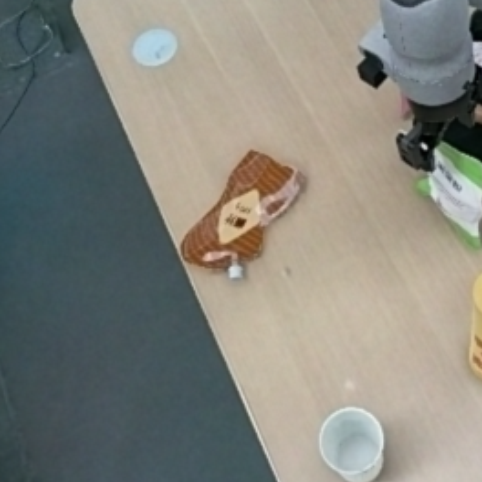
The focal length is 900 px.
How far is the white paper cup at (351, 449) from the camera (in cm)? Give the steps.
Actual size: about 8.7 cm
Endpoints: (351, 407), (351, 481)
Apparent size = 481 - 407 = 74 px
Depth = focal length * actual size / apparent size = 900 * 8.7 / 74 = 105.8 cm
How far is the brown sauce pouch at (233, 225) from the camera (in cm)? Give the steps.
Actual size: about 18.4 cm
Endpoints: (204, 266), (280, 163)
Apparent size = sqrt((280 - 204)^2 + (266 - 163)^2) = 128 px
Depth = focal length * actual size / apparent size = 900 * 18.4 / 128 = 129.4 cm
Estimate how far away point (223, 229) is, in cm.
128.0
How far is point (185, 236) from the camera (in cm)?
129.2
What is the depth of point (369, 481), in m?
1.093
